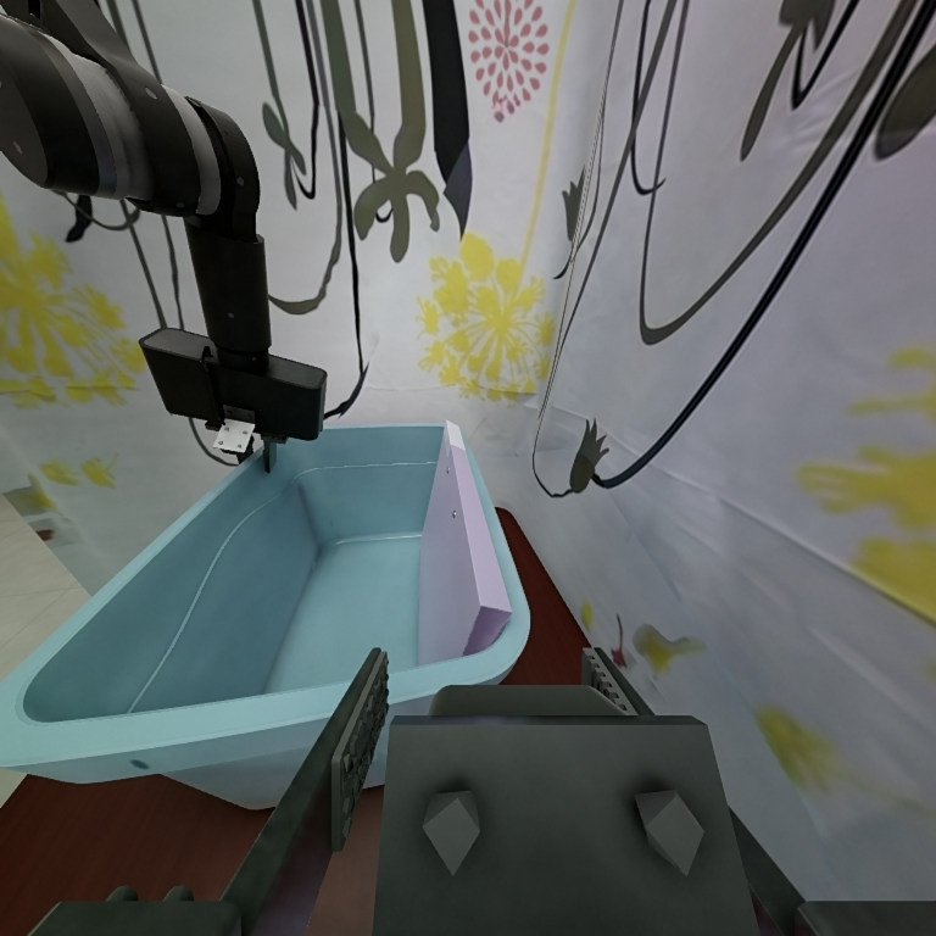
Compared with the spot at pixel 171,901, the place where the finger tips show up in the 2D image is higher.
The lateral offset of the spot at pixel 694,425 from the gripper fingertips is 0.172 m right.
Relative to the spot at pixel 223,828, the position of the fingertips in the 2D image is higher.
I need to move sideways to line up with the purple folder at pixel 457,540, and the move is 0.016 m left.
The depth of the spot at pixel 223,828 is 0.251 m.
